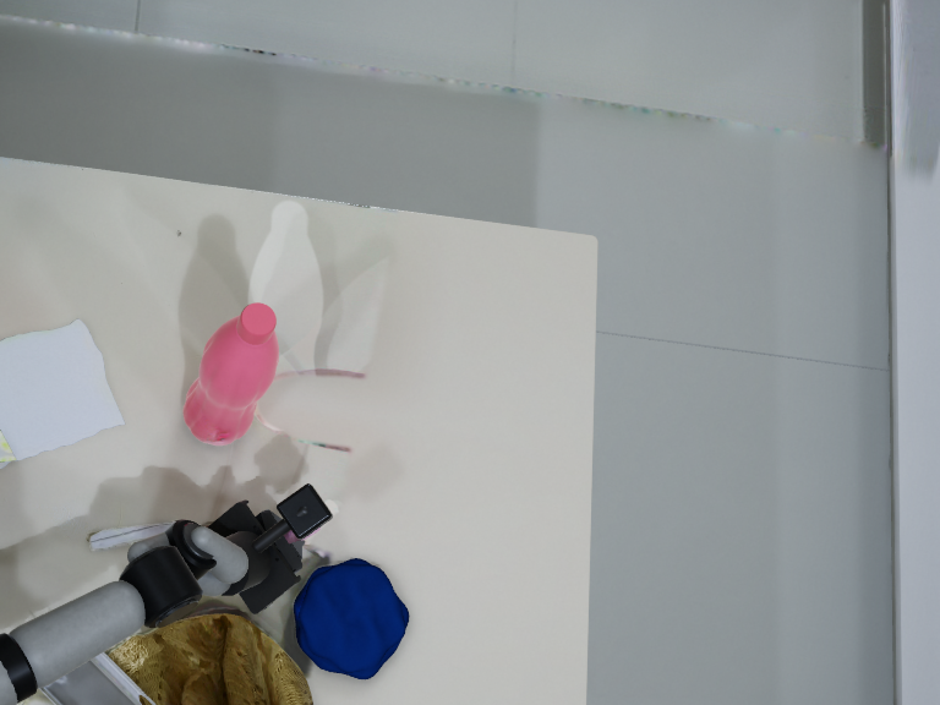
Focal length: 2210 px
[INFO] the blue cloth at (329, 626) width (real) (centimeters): 12
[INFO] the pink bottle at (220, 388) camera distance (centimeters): 223
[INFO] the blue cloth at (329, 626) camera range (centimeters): 233
